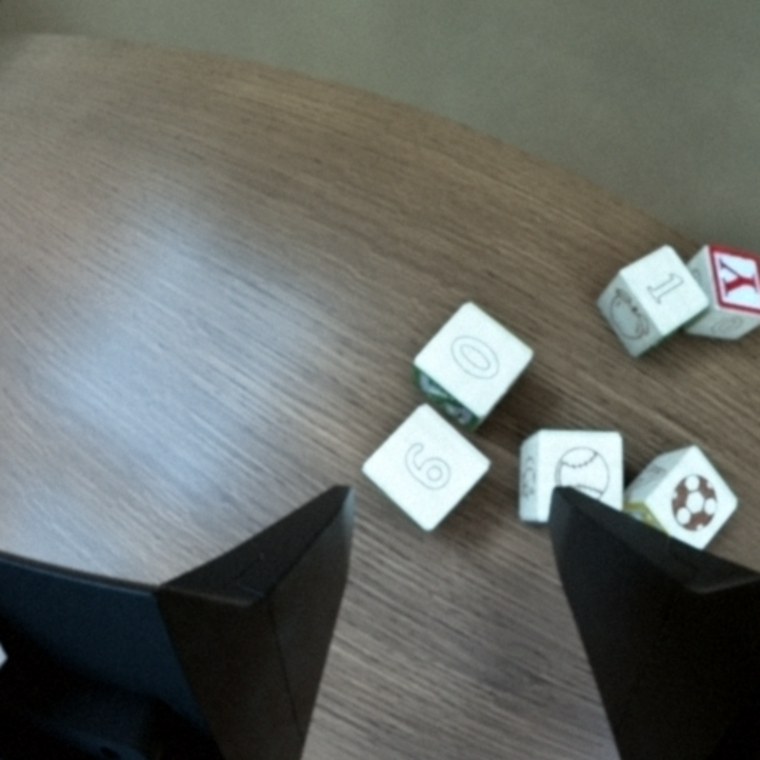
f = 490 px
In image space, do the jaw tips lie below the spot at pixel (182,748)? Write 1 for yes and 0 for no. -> 0
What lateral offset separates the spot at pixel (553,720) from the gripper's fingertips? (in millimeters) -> right 45 millimeters
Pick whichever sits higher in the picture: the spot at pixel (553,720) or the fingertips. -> the fingertips
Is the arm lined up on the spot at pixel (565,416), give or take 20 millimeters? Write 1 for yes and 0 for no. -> 0
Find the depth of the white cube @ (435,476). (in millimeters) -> 151 millimeters
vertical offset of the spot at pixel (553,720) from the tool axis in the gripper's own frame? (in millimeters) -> down 112 millimeters
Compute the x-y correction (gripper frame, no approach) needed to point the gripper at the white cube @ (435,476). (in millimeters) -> left 2 millimeters and down 12 millimeters
